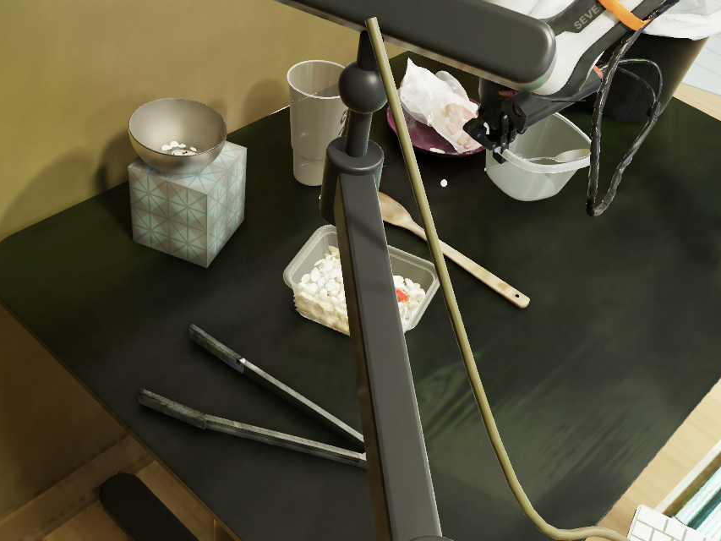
The wooden spoon located at [463, 263] — depth? Reply in plain English.
Looking through the camera, the wooden spoon located at [463, 263] is about 124.1 cm away.
Report the point-to-point distance between the grey bowl located at [177, 124] and the wooden spoon located at [463, 263]. Reply in plain English.
distance from the grey bowl located at [177, 124] to the wooden spoon located at [463, 263] is roughly 43.6 cm
distance from pixel [191, 132] to the clear container located at [317, 253]? Reply in plain English.
Measured point to point, pixel [191, 132] and the clear container located at [317, 253] are 23.2 cm apart.
